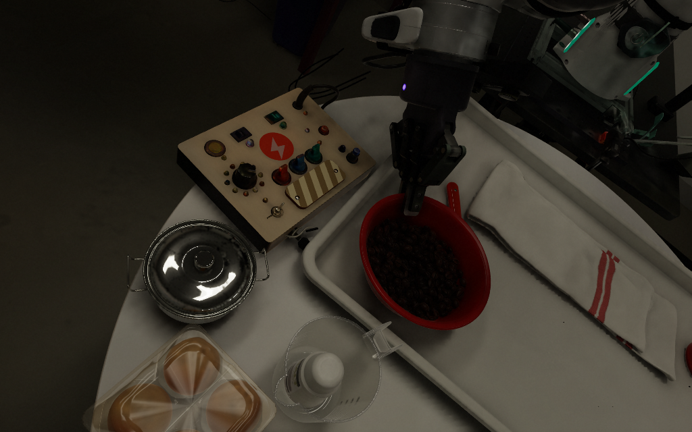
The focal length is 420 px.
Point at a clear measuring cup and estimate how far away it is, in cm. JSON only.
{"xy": [326, 337], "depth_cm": 39.6}
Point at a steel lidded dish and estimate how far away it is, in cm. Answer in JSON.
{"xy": [179, 316], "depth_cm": 36.1}
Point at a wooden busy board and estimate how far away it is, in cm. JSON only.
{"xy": [310, 156], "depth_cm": 50.8}
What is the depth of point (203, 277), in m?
0.377
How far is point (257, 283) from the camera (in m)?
0.441
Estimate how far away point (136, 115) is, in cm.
135.0
